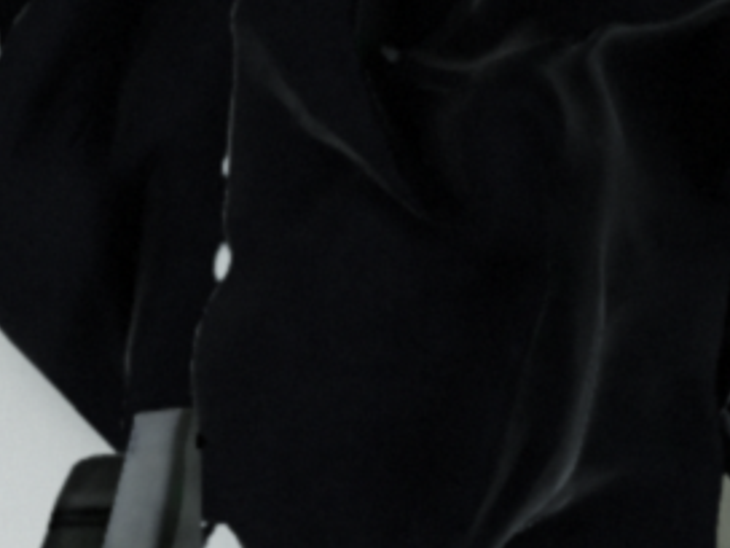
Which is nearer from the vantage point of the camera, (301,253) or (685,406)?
(301,253)

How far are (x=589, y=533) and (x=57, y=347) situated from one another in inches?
5.55

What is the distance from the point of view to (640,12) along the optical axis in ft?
0.832

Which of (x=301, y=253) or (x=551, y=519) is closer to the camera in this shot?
(x=301, y=253)

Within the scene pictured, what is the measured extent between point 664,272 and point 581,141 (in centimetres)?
6.3

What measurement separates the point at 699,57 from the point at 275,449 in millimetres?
128

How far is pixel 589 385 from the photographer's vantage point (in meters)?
0.280

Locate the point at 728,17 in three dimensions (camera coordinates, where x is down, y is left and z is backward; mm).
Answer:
(-53, -74, -290)

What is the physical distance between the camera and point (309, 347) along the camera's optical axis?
26.9cm

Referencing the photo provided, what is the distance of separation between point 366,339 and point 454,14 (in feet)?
0.245

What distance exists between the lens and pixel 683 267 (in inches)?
12.19

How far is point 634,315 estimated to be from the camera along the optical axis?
0.300m

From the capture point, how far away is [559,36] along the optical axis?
0.255m

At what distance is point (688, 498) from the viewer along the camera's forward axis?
0.331 metres

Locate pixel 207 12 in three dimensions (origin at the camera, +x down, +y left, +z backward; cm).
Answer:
(-6.1, 3.6, -31.5)

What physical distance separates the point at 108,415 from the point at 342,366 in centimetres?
12.7

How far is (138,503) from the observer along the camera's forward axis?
127 mm

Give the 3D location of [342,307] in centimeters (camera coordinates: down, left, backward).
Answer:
(0.6, 0.5, -26.4)

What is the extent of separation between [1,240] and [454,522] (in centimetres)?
14.6

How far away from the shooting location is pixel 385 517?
266 mm
